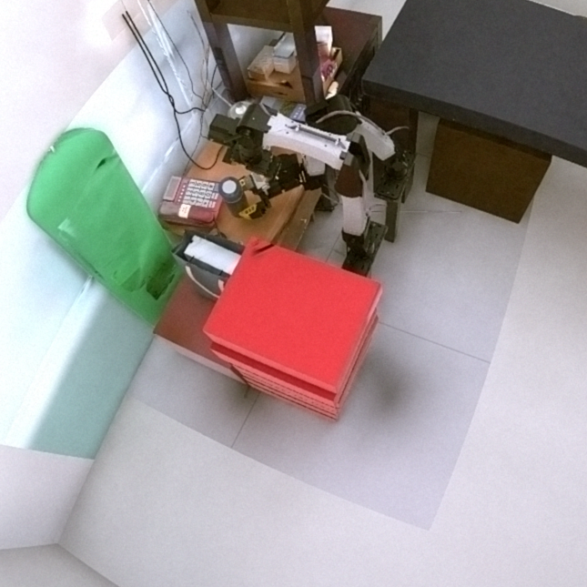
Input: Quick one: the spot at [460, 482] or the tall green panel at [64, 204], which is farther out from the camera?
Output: The spot at [460, 482].
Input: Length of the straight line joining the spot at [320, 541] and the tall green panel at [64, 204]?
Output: 1.32 m.
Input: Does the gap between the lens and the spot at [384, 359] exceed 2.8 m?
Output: Nope.
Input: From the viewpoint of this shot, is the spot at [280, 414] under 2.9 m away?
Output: Yep.
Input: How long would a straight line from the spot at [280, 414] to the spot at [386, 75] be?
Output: 1.20 m.
